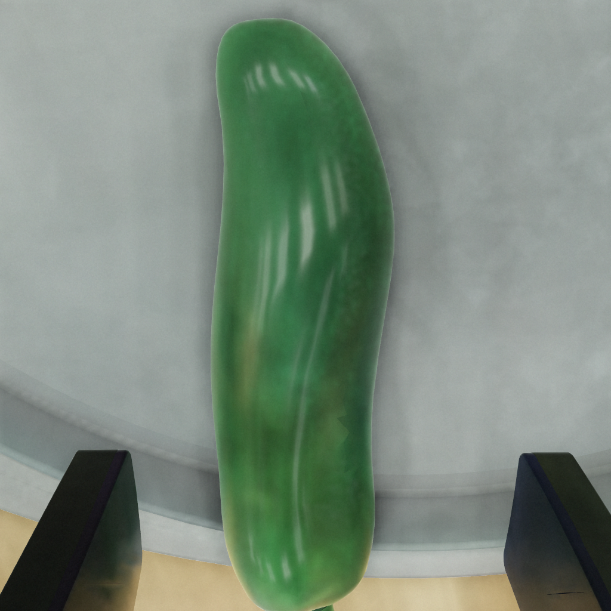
The photo places the small green chili pepper seen at [304, 295] at a depth of 9.4 centimetres.
The camera is separated from point [451, 140] by 11.3 centimetres.
The camera's distance to point [425, 521] is greater than its distance to point [426, 68] by 3.4 centimetres.
Point [318, 559] sits 11.6 centimetres from the camera.
The Euclidean distance from the small green chili pepper seen at [304, 295] to point [234, 494] measures 4.1 centimetres.
The 3D distance between point [451, 140] and point [318, 559] comes to 8.0 centimetres.
Comparing how far point [567, 605] and point [234, 494] are from the camera, the nearer is point [567, 605].
Seen from the camera, point [288, 192] lies at a depth of 8.9 centimetres.
